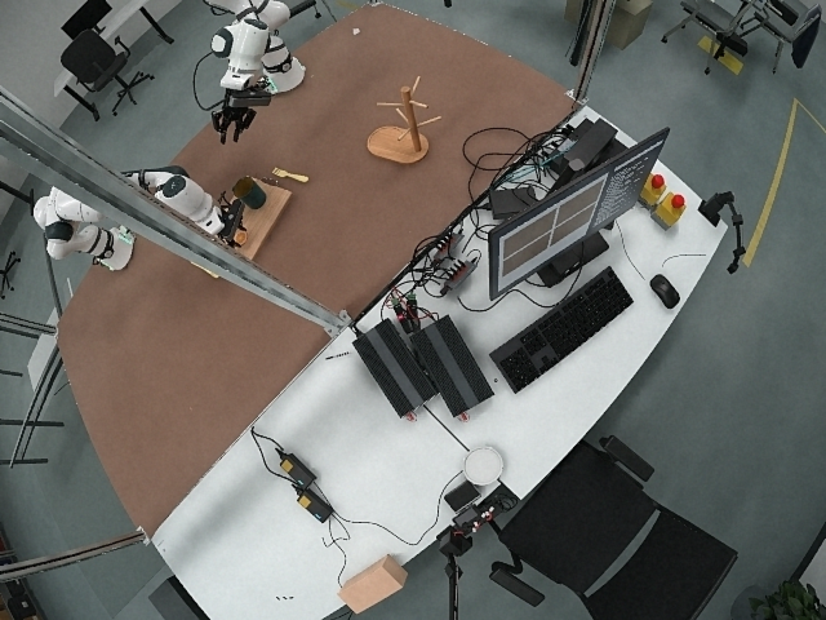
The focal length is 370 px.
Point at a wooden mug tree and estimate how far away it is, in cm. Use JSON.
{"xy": [404, 141], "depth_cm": 114.2}
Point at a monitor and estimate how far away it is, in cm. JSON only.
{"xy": [551, 222], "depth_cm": 69.6}
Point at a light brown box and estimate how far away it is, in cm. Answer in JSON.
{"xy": [369, 579], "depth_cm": 80.1}
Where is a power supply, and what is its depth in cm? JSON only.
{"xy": [389, 350], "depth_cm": 96.1}
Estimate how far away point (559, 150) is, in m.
1.026
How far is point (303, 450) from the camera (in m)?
0.994
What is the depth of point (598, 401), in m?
0.906
